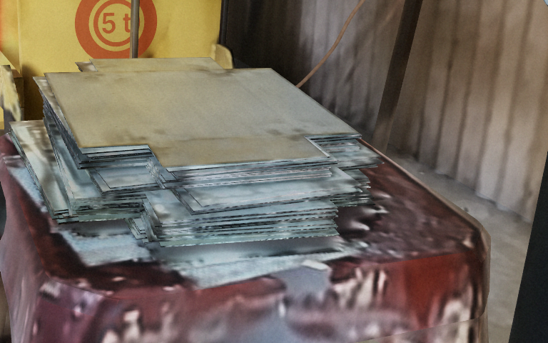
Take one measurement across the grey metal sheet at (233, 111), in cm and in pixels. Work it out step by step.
True size ≈ 21.1 cm
Endpoints: (62, 114), (328, 110)
Size in pixels = √((328 - 62)² + (114 - 110)²) = 266 px
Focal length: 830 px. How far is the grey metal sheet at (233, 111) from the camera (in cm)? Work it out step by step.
Depth = focal length · true size / size in pixels = 830 · 21.1 / 266 = 65.8 cm
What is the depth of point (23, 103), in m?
1.721
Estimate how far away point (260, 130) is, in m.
0.619
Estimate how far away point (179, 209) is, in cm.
52.8
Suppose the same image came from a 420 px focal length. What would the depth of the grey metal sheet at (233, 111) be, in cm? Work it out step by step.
Depth = focal length · true size / size in pixels = 420 · 21.1 / 266 = 33.3 cm
